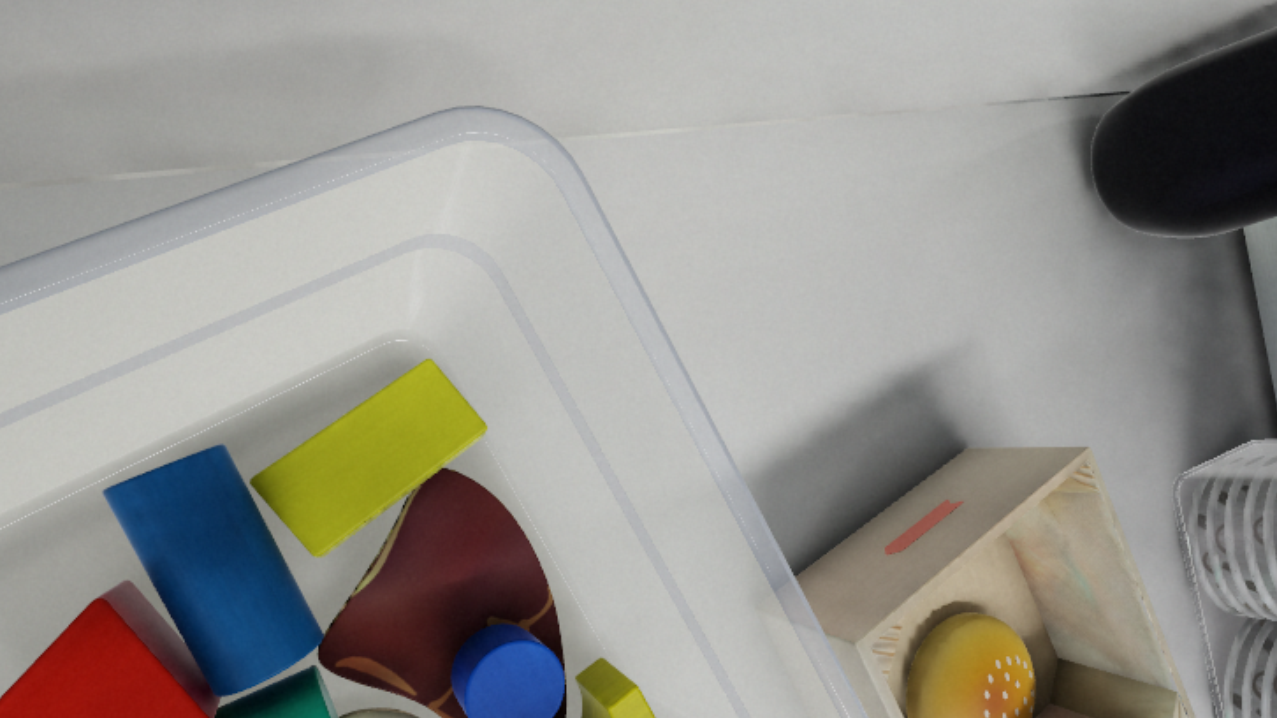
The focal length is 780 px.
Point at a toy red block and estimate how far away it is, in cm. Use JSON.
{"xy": [92, 704], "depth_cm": 17.8}
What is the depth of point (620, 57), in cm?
22.1
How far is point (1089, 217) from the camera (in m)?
0.410
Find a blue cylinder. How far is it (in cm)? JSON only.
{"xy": [234, 588], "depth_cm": 19.8}
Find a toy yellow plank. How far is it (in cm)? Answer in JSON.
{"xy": [387, 460], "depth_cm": 22.7}
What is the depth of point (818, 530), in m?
0.320
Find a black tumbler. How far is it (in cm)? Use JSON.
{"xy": [1247, 164], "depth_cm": 33.9}
